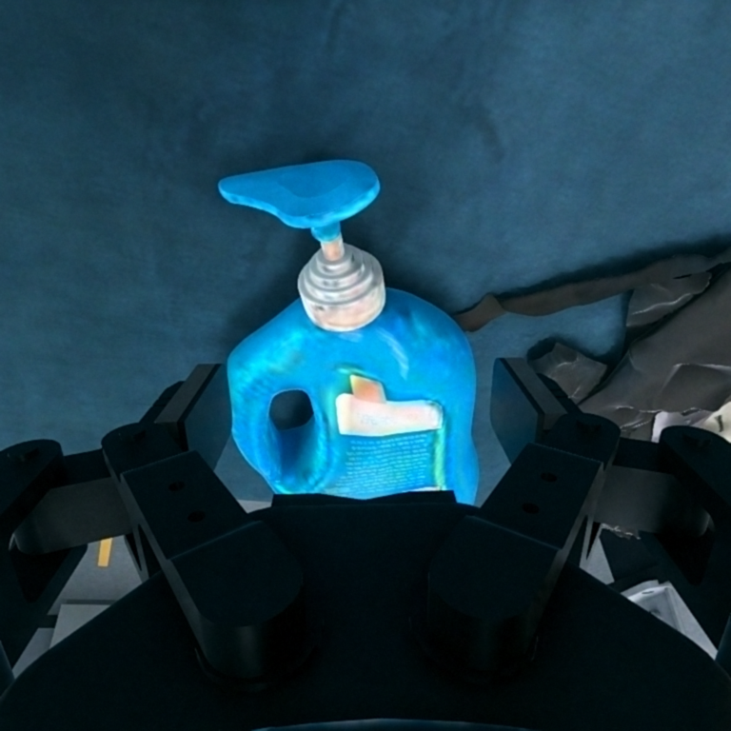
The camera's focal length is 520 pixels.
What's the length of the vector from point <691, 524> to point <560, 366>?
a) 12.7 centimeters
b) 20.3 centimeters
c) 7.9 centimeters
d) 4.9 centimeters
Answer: b)
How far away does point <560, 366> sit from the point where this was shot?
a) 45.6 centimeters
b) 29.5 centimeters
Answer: b)
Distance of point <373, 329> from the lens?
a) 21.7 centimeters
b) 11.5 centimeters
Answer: a)
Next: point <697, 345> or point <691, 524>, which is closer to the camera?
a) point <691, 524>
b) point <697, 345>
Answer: a)
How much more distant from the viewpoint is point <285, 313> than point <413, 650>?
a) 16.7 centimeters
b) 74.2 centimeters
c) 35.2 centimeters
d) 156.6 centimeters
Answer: a)
